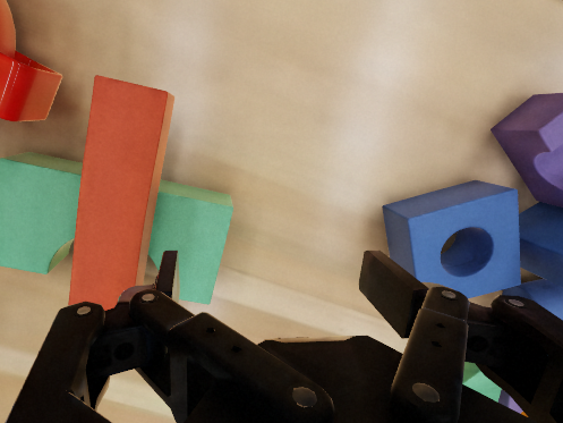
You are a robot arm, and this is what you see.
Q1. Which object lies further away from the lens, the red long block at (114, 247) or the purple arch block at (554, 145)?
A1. The purple arch block.

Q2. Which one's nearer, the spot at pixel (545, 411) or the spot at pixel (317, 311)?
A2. The spot at pixel (545, 411).

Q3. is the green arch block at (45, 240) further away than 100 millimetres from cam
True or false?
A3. True.

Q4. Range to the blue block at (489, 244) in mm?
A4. Around 271 millimetres.

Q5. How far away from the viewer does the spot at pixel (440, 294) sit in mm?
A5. Around 124 millimetres.

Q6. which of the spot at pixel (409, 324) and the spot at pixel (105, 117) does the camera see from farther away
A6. The spot at pixel (105, 117).

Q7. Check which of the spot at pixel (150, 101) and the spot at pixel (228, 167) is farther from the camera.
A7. The spot at pixel (228, 167).

